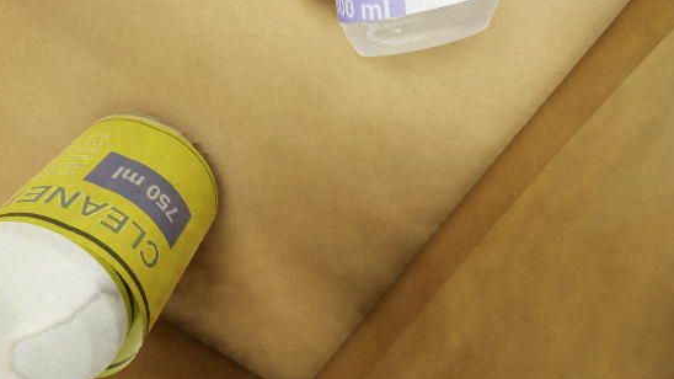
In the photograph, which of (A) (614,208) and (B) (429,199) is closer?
(A) (614,208)

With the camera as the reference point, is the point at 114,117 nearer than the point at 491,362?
No

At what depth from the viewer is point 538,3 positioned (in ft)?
1.092

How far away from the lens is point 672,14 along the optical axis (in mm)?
275

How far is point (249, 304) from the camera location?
1.410 ft

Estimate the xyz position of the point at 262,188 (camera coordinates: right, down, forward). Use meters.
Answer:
(-0.040, 0.000, 0.394)

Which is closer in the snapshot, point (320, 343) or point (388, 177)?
point (388, 177)

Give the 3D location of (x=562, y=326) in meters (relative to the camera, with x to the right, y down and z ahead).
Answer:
(0.064, 0.039, 0.205)

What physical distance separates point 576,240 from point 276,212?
0.668ft

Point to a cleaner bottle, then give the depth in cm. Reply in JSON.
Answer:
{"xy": [79, 268], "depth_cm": 27.3}

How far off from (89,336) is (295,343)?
0.185 metres

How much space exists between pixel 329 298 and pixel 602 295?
239mm

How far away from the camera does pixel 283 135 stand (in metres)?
0.378

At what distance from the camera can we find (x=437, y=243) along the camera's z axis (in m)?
0.375

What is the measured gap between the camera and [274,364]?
1.470 ft

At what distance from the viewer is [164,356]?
0.421 m

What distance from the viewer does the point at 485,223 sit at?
327 mm

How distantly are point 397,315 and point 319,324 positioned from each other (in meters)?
0.078
